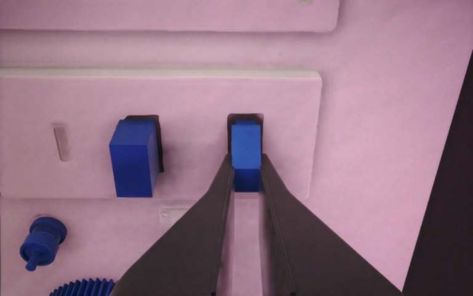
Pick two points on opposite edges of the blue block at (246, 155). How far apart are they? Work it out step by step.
Physical span ≈ 2.5 cm
Edge pixels: (246, 120), (246, 192)
Apparent span = 192 − 120 = 72 px
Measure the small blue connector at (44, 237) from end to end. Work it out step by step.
Physical span ≈ 2.3 cm
Edge pixels: (28, 270), (54, 218)
Apparent span = √((54 − 28)² + (270 − 218)²) = 58 px
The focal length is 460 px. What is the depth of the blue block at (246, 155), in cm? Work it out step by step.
Depth = focal length × physical span ÷ apparent span = 460 × 2.5 ÷ 72 = 16.0 cm
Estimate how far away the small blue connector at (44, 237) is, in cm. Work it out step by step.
Depth = focal length × physical span ÷ apparent span = 460 × 2.3 ÷ 58 = 18.2 cm
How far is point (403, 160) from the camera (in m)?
0.178
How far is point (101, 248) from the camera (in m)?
0.201
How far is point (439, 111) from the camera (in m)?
0.166
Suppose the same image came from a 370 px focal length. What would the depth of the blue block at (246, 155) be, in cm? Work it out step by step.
Depth = focal length × physical span ÷ apparent span = 370 × 2.5 ÷ 72 = 12.8 cm
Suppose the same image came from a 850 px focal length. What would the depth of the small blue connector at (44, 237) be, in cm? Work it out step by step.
Depth = focal length × physical span ÷ apparent span = 850 × 2.3 ÷ 58 = 33.7 cm
